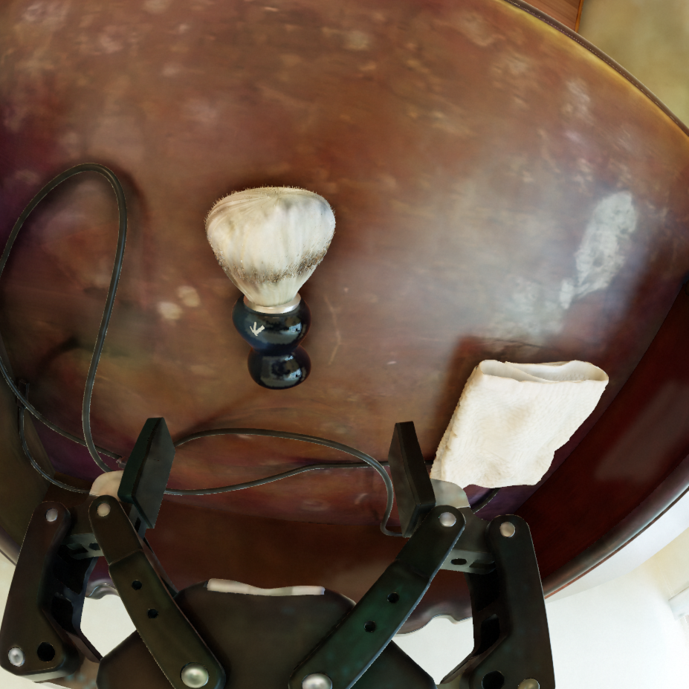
Q: What advance is still needed to bring the fingertips level with the black handled shaving brush seen at 276,261 (millimetres)? Number only.
A: 32
Q: What advance is still needed to bring the fingertips level with the black cable seen at 89,166 (millimetres)? Number only.
A: 73
Q: What advance is still needed to bring the fingertips level with the white towel seen at 505,412 (millimetres)? Number only.
A: 54
Q: What advance is still needed to bring the fingertips level with pixel 4,183 (millimetres)? Number only.
A: 78
Q: What advance is still needed to bring the fingertips level with pixel 642,340 (millimetres)? Number only.
A: 81
Q: What advance is still needed to bring the fingertips level with pixel 241,533 (millimetres)? Number only.
A: 64
Q: Would you say the black cable seen at 89,166 is left or right of the gripper?
A: left
Q: Compared with the jaws, is the white towel seen at 505,412 on the left or the right?
A: right
